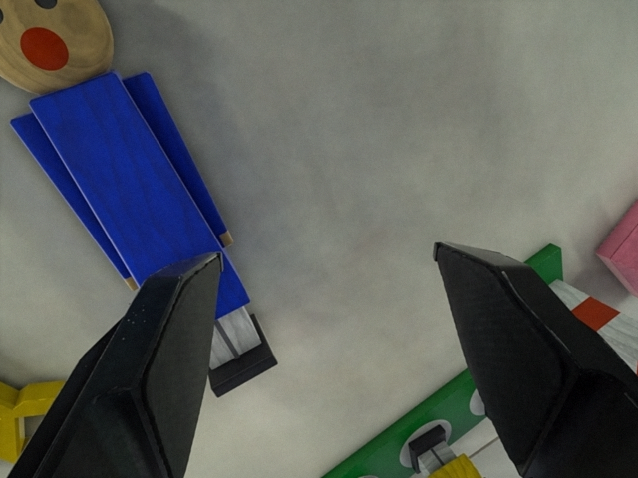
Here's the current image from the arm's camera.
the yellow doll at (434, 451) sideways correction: right by 0.08 m
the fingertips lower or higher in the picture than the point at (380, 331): higher
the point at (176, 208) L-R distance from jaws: left by 0.05 m
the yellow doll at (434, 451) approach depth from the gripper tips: 0.05 m
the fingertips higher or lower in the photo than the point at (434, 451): higher
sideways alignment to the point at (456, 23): right by 0.06 m
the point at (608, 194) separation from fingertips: 0.24 m
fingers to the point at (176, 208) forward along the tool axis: 0.02 m
